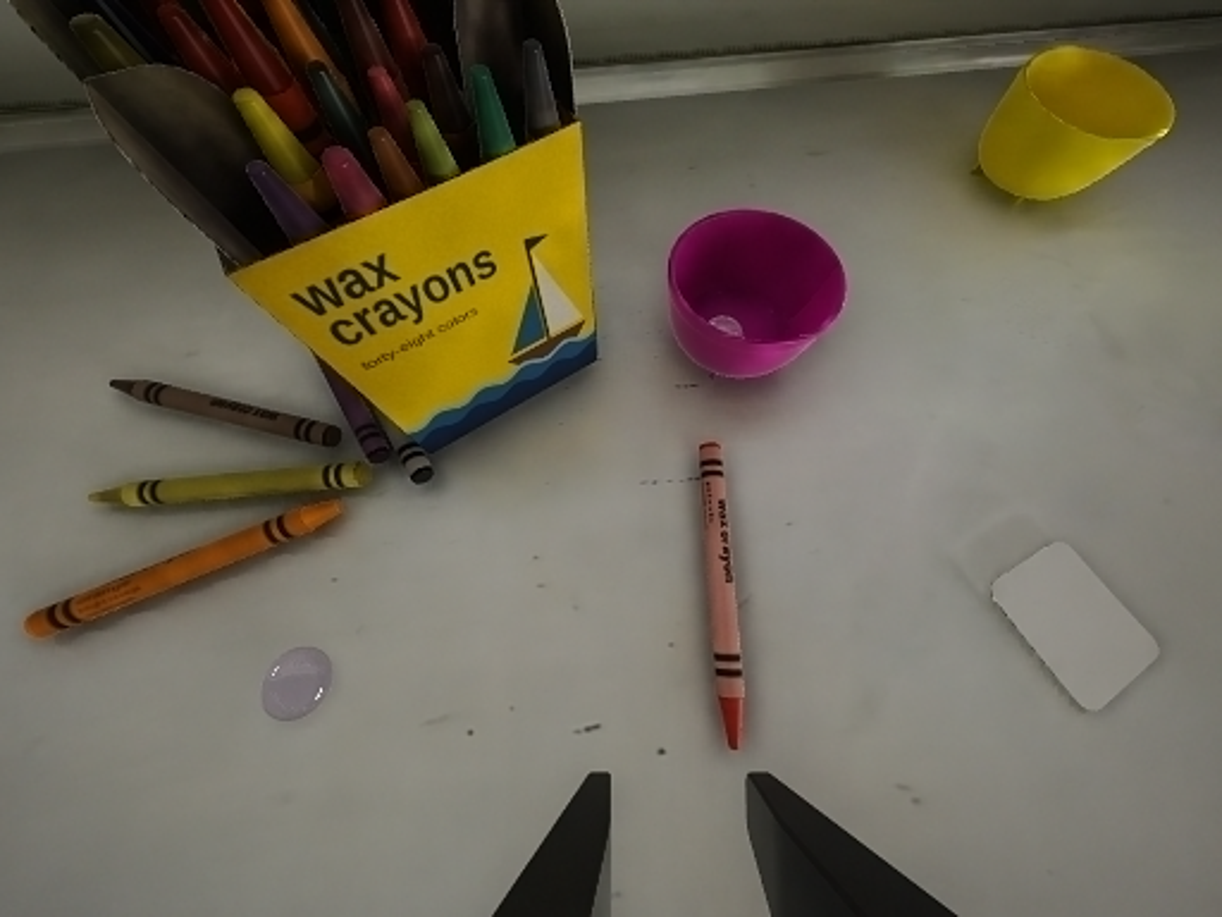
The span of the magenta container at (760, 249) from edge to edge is 5.8 cm.
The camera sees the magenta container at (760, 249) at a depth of 15.7 cm.
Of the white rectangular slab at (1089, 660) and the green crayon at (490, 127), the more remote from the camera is the white rectangular slab.
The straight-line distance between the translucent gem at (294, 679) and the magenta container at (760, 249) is 20.9 cm.
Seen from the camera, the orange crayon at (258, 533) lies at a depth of 13.2 cm.
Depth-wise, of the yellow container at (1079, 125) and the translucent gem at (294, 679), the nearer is the translucent gem.
